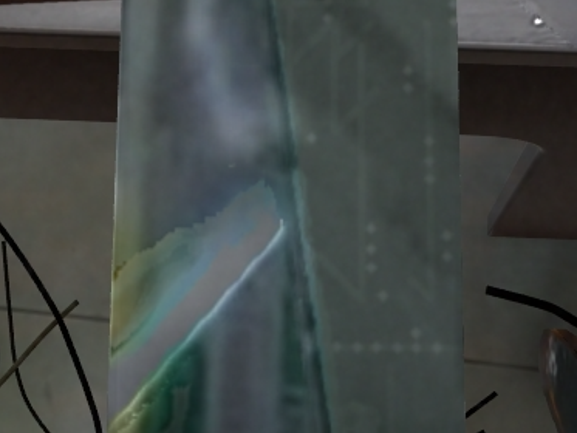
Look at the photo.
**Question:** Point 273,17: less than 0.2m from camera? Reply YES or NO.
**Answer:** YES

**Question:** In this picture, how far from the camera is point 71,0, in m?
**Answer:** 0.216m

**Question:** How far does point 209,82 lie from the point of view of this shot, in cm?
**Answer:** 11.5cm

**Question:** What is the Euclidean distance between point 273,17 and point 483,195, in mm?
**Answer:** 492mm

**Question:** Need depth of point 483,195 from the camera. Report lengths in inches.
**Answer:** 23.2in

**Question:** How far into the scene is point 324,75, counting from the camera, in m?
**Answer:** 0.116m

